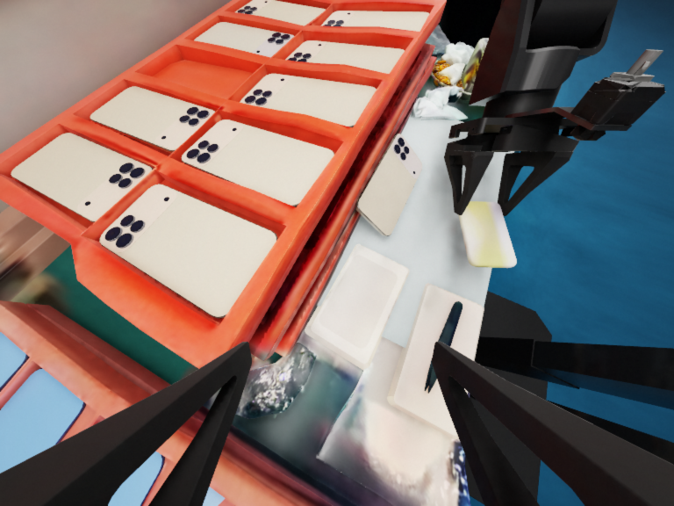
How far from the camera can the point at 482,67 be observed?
20.7cm

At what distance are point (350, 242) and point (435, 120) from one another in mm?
333

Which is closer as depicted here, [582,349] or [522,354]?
[582,349]

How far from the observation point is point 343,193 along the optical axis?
0.24 m

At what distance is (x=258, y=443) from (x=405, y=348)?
0.664 ft

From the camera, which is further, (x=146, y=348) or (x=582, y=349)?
(x=582, y=349)

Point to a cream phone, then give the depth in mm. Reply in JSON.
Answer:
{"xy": [287, 169], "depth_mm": 196}

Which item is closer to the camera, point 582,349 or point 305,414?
point 305,414

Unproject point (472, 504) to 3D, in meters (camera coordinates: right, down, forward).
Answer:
(0.494, 0.917, 0.715)

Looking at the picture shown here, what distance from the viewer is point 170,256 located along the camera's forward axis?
0.552ft

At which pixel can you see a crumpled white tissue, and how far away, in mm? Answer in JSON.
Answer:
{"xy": [440, 97], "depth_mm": 427}

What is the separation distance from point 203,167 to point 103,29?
34.2 cm

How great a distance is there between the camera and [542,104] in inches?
7.23

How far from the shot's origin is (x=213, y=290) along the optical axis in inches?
5.94

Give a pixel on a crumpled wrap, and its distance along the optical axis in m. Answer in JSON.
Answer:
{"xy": [270, 399], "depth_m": 0.223}

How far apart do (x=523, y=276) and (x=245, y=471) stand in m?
1.35

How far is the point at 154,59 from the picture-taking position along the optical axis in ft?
1.00

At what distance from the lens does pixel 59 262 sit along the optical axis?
1.024 feet

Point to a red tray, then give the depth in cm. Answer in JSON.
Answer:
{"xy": [132, 375], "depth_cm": 23.1}

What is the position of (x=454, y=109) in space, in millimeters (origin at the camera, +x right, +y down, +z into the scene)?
(256, -314, 428)

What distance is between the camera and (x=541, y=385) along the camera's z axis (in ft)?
2.10
